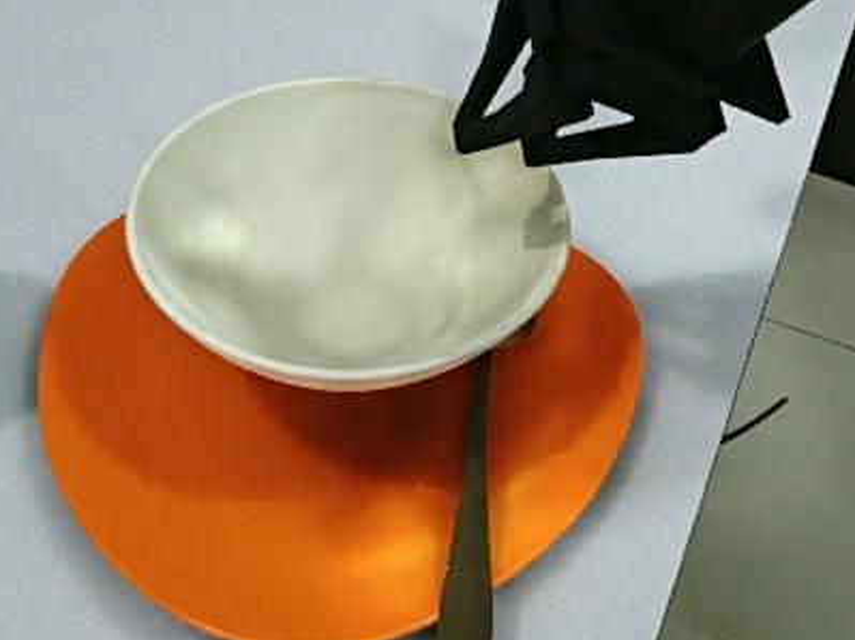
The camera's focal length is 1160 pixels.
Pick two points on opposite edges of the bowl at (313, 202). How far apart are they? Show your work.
Physical size: about 16.8 cm
Edges: (126, 234), (569, 234)
Apparent size = 569 - 126 = 443 px
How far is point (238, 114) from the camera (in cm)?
49.1
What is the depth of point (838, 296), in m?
1.697
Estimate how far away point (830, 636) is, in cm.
128.4
